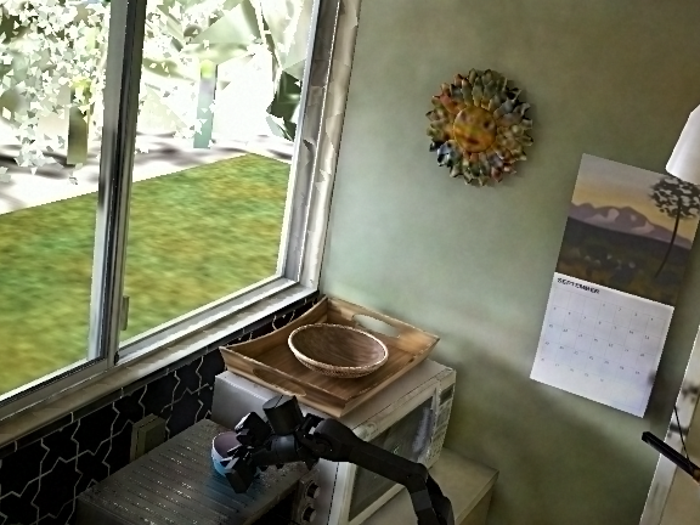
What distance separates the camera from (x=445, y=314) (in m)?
2.719

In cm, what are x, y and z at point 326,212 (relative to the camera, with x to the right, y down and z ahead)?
(-6.8, -14.4, 282.5)

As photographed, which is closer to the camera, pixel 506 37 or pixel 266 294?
pixel 506 37

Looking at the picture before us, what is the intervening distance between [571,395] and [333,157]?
0.915 m

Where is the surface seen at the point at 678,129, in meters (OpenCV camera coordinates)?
(0.762, -0.309, 2.304)

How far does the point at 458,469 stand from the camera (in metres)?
2.722

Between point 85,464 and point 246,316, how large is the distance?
655mm

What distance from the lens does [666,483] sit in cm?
250.7

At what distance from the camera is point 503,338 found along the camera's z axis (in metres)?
2.650

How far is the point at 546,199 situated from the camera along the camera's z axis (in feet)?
8.204

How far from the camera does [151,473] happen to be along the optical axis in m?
2.024

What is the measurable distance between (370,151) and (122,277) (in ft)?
2.793

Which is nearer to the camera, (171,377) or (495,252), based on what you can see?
(171,377)

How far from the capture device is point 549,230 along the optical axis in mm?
2515

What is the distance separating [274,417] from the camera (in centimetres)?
187.8

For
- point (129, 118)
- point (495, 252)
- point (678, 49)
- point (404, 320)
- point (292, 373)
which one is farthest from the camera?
point (404, 320)

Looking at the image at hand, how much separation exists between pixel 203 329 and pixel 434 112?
821mm
